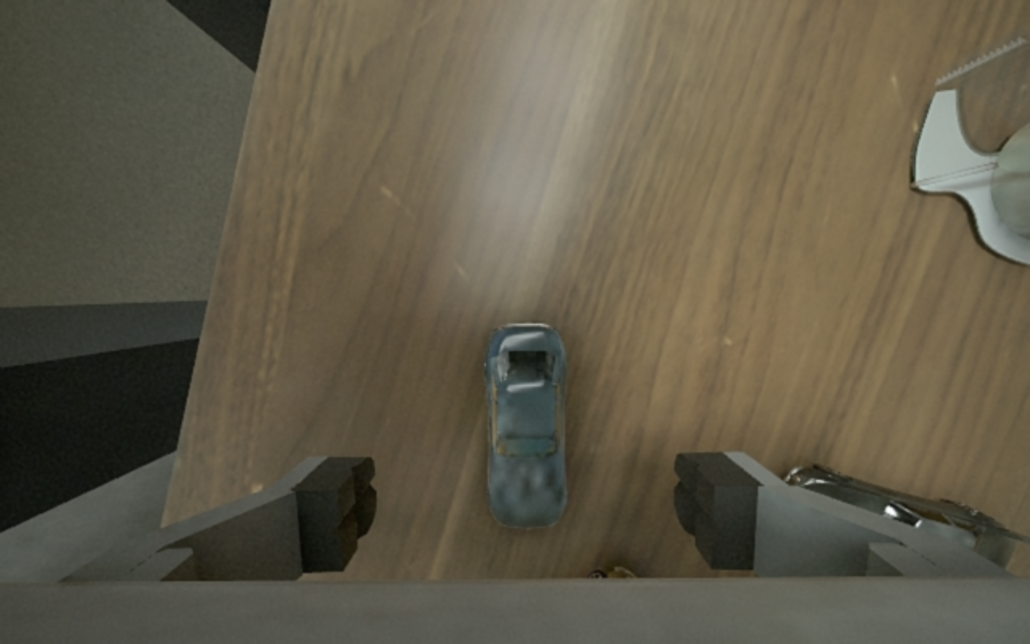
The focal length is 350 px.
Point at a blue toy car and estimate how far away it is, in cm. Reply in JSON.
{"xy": [539, 401], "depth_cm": 11.0}
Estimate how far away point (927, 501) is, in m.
0.123
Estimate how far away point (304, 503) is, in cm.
7.0
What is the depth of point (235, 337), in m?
0.131
